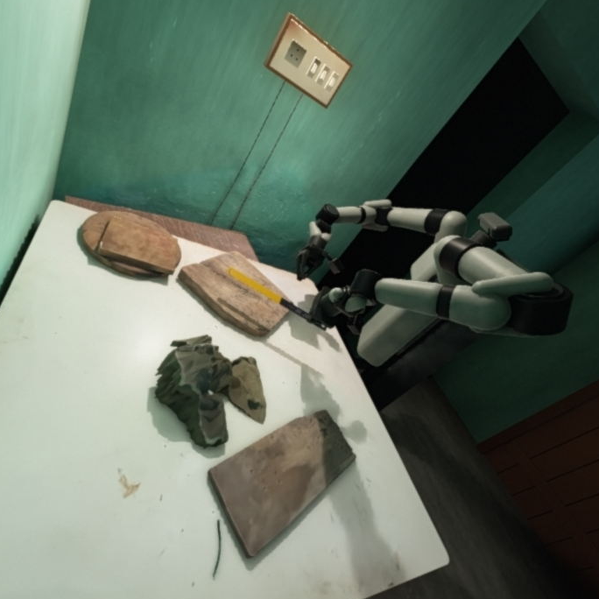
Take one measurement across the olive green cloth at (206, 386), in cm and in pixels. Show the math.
Actual size ≈ 21.8 cm
Edges: (196, 337), (219, 444)
Apparent size = sqrt((219 - 196)^2 + (444 - 337)^2) = 109 px
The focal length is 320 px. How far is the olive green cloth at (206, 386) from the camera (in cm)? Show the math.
Distance = focal length * actual size / apparent size = 320 * 21.8 / 109 = 64.0 cm
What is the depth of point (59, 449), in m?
0.488
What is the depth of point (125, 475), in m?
0.508
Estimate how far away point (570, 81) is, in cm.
132.2
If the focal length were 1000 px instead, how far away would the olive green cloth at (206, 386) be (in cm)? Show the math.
Distance = focal length * actual size / apparent size = 1000 * 21.8 / 109 = 200.0 cm
